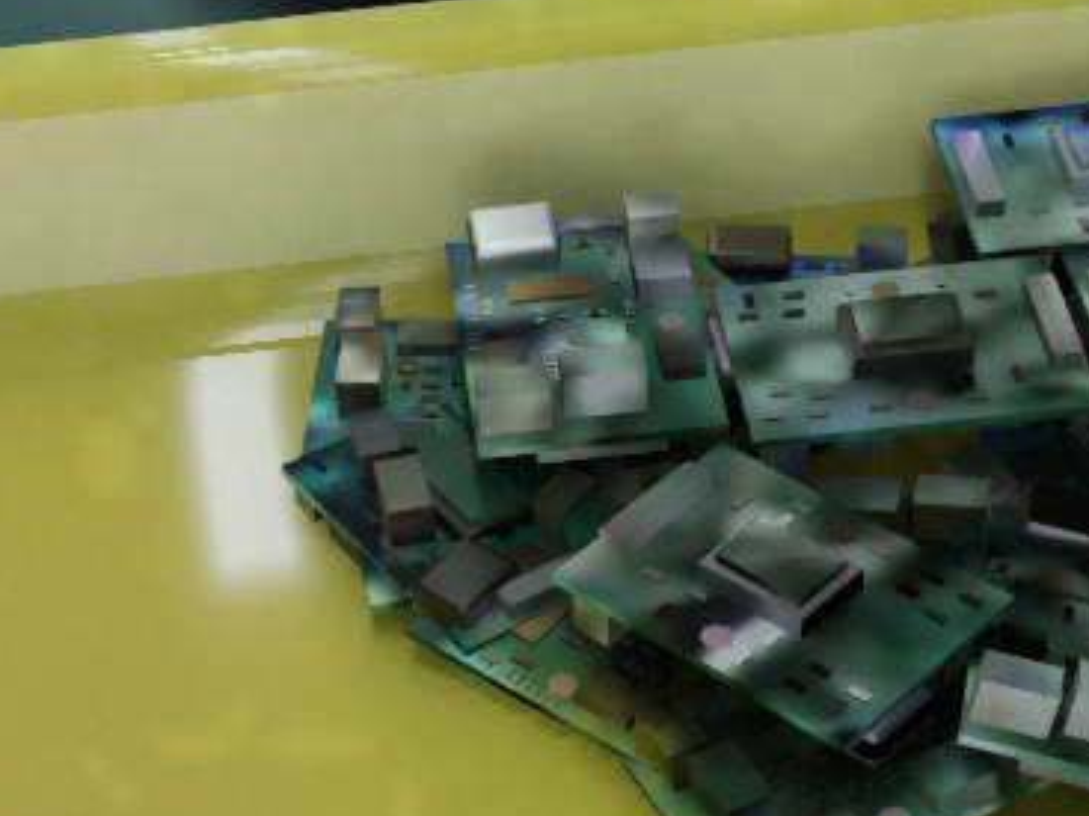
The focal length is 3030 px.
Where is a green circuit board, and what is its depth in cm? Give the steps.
Pixel: (547, 301)
Edges: (460, 347), (699, 309)
Size in the image = sqrt((699 - 460)^2 + (347 - 309)^2) = 242 px
Physical size: about 2.3 cm
Depth = focal length * physical size / size in the image = 3030 * 2.3 / 242 = 28.8 cm
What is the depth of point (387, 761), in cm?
27.0
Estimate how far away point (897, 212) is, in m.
0.317
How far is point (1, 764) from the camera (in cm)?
27.3
